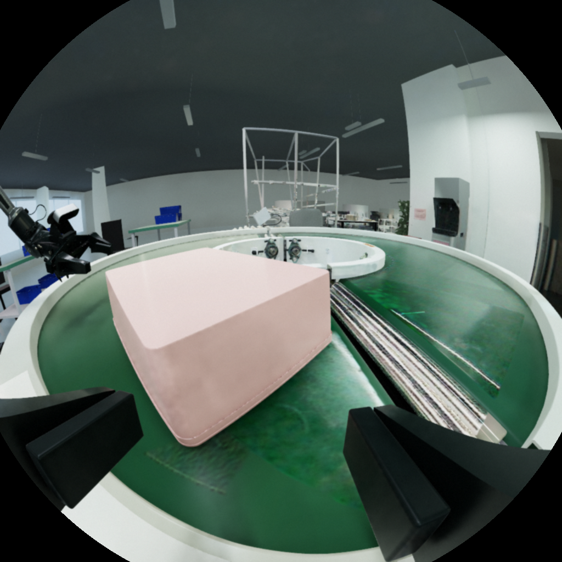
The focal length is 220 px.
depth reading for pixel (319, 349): 260 mm.
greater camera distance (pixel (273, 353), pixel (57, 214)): Pixel (57, 214).
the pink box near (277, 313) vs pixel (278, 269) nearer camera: The pink box near (277, 313).
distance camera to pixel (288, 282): 223 mm.
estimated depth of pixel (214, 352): 145 mm.
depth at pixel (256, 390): 184 mm.
